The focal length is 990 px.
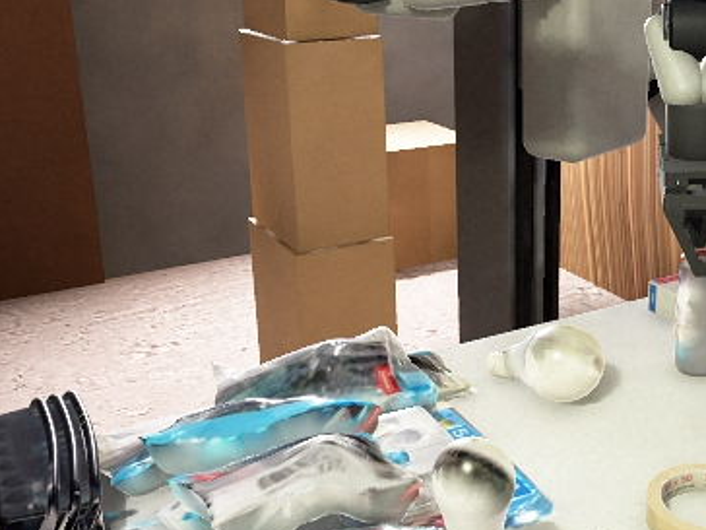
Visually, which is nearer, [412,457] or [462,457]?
[462,457]

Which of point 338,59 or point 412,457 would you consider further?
point 338,59

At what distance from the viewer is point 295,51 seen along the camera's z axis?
2.050 metres

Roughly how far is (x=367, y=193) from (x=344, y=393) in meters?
1.383

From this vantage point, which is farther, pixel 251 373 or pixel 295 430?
pixel 251 373

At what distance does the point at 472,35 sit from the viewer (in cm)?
126.1

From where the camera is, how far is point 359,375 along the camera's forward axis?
86.2 cm

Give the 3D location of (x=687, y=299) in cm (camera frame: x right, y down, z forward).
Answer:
(31.8, 3.4, 92.0)

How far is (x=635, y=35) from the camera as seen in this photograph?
3.861ft

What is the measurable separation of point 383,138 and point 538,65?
104.2 centimetres

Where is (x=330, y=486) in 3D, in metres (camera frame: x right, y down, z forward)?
(-0.014, 0.149, 0.691)

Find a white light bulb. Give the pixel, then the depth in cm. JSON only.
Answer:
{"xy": [470, 515], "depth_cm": 61.9}

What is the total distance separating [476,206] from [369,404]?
0.596 meters

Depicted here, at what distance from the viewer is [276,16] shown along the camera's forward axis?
2.082m

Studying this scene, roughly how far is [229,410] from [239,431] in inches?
1.01

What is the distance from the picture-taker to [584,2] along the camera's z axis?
1096 mm

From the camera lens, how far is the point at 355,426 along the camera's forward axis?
794 mm

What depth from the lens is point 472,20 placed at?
49.39 inches
